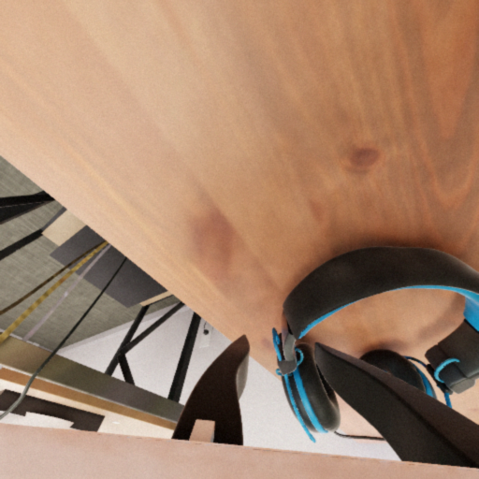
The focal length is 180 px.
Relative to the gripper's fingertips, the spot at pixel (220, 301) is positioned 5.1 cm left, 2.8 cm up and 2.3 cm forward.
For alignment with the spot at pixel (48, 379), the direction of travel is left.
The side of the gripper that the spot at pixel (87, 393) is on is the left.
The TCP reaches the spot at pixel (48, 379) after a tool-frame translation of 33.8 cm left, 11.1 cm down and 16.3 cm forward.
